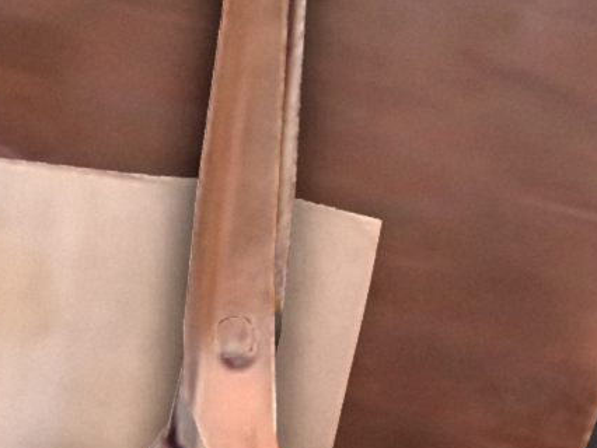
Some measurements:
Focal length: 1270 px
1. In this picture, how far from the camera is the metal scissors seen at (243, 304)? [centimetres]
approximately 18.0 cm
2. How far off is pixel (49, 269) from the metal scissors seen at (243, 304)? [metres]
approximately 0.029 m
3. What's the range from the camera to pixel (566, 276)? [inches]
approximately 7.7 in
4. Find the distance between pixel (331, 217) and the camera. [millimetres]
approximately 187 mm
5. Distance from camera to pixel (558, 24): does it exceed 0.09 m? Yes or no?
yes
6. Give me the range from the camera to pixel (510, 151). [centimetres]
approximately 18.9 cm
